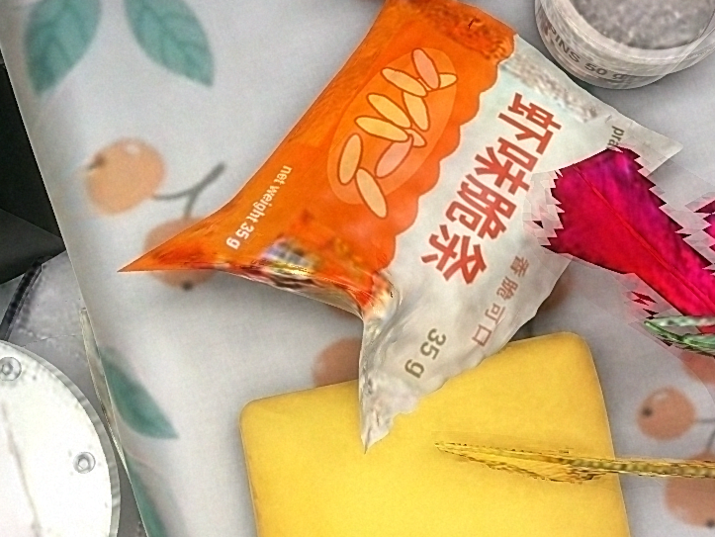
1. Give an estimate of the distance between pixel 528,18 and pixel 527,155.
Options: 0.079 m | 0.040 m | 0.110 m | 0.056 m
0.056 m
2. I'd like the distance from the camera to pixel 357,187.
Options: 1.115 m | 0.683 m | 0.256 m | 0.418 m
0.256 m
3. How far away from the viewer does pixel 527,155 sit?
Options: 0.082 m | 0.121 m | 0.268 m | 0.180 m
0.268 m
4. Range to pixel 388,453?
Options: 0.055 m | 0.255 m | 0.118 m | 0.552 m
0.255 m
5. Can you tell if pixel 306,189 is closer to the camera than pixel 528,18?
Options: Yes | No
Yes
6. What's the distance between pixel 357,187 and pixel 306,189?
0.013 m
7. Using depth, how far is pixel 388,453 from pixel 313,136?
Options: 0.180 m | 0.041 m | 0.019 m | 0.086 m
0.086 m
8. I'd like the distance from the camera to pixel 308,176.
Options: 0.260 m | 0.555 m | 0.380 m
0.260 m
